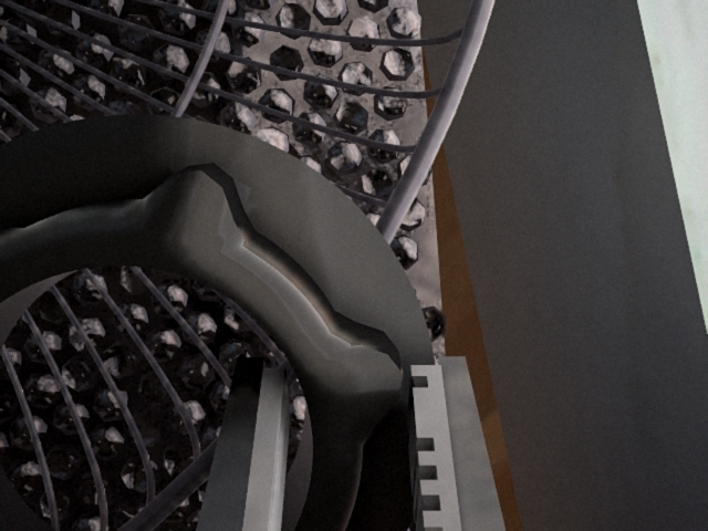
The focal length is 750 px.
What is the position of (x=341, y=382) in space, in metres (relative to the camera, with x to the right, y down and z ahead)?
(-0.002, 0.014, 0.093)

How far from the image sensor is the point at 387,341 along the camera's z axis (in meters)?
0.10

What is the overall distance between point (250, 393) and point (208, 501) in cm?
1.6

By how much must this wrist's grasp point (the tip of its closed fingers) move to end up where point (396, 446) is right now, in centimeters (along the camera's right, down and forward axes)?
(0.7, 0.9, 0.8)

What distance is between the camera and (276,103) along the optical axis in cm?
21.2

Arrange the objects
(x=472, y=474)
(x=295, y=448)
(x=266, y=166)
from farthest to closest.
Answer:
1. (x=295, y=448)
2. (x=266, y=166)
3. (x=472, y=474)

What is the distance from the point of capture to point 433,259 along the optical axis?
217 mm

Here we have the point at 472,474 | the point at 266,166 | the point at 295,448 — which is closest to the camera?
the point at 472,474

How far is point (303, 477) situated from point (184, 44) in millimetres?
132

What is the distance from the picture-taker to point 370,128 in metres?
0.22

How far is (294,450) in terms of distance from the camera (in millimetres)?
208

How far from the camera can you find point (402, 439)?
11.2cm

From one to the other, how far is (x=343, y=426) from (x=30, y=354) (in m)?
0.15

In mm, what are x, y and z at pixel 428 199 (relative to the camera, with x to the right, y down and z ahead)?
(22, -19, 217)

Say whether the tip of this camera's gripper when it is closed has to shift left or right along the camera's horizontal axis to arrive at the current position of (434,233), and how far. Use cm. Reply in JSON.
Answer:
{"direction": "right", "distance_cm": 2.4}

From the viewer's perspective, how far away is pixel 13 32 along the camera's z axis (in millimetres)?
210

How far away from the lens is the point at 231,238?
0.09 meters

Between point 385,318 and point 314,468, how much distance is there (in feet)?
0.09

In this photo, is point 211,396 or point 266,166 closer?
point 266,166

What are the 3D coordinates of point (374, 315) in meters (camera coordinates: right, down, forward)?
(0.003, 0.007, 0.110)

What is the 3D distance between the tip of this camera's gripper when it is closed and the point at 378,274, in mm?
18

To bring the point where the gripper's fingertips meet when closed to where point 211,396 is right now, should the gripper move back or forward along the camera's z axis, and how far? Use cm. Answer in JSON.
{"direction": "forward", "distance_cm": 10.6}

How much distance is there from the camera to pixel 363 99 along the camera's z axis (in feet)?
0.72

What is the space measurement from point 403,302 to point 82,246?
0.152 ft

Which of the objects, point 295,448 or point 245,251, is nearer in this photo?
point 245,251

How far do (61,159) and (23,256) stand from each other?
0.02m

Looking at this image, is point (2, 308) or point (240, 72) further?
point (240, 72)
